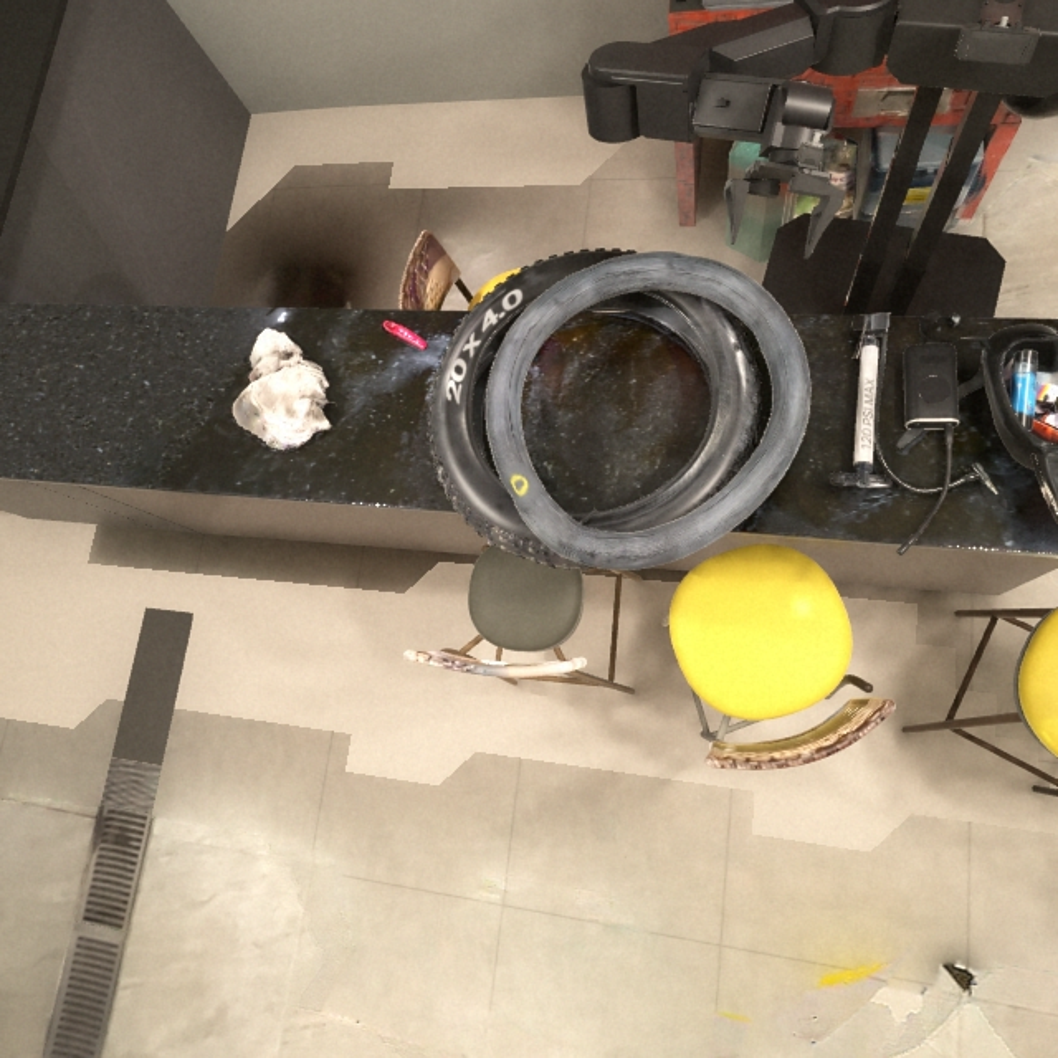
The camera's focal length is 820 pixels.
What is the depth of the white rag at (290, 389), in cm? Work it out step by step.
Physical size: about 18.8 cm
Opposite edges: (271, 446), (302, 355)
Size in the image = sqrt((302 - 271)^2 + (446 - 355)^2) = 96 px
Distance = focal length * physical size / size in the image = 820 * 18.8 / 96 = 160.6 cm
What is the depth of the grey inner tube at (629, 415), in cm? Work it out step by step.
Physical size: about 52.1 cm
Opposite edges: (503, 484), (793, 326)
Size in the image = sqrt((793 - 503)^2 + (484 - 326)^2) = 330 px
Distance = focal length * physical size / size in the image = 820 * 52.1 / 330 = 129.5 cm
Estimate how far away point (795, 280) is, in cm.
231.6
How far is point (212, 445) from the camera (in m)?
1.64
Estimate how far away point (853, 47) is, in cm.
121.1
